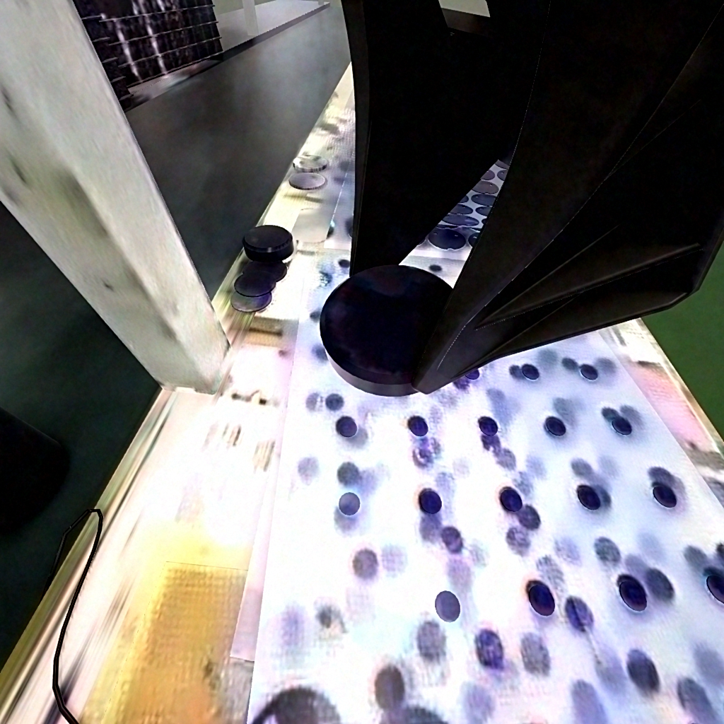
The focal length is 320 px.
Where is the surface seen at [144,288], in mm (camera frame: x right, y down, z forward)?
(-117, -39, 172)

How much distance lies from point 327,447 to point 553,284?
17.4cm

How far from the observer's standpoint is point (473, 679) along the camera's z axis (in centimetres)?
15.1

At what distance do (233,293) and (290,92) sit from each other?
960 millimetres

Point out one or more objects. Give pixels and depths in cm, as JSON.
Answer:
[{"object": "black disc", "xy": [247, 281], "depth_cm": 34.2}, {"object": "round cap", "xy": [313, 182], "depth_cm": 50.4}, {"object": "grey frame post", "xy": [68, 165], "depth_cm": 12.5}]

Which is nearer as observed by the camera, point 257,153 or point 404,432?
point 404,432

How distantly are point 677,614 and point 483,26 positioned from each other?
0.277 m

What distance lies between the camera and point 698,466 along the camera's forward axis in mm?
232

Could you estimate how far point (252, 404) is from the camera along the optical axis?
0.254m

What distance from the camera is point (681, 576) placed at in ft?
0.595

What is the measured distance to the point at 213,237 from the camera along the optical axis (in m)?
0.448

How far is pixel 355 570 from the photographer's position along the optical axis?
17.5 centimetres

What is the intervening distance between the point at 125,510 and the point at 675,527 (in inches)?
13.57

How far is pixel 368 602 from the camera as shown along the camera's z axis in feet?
0.547

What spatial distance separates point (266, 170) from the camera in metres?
0.597

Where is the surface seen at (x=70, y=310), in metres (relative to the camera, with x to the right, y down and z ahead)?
(-0.317, -0.057, 0.347)

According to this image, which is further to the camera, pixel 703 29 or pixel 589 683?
pixel 589 683

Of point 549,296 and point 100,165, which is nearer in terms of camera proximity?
point 549,296
